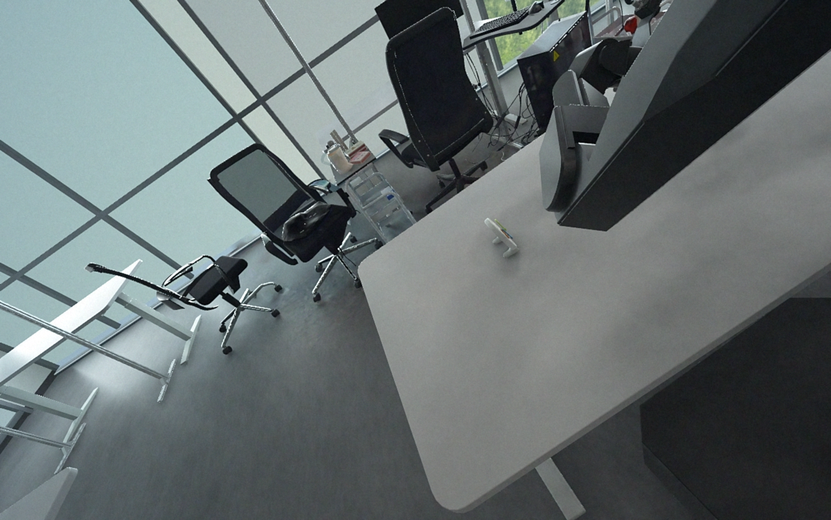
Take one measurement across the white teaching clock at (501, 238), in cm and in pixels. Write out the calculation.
True size ≈ 10.1 cm
Endpoints: (486, 218), (513, 254)
Size in the image = √((513 - 486)² + (254 - 218)²) = 45 px
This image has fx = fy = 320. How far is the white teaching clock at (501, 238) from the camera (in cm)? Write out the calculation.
Depth = focal length · true size / size in the image = 320 · 10.1 / 45 = 71.8 cm
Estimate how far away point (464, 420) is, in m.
0.526
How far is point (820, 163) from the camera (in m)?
0.525
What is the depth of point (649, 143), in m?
0.268
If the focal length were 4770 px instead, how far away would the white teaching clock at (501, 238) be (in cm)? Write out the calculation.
Depth = focal length · true size / size in the image = 4770 · 10.1 / 45 = 1070.6 cm
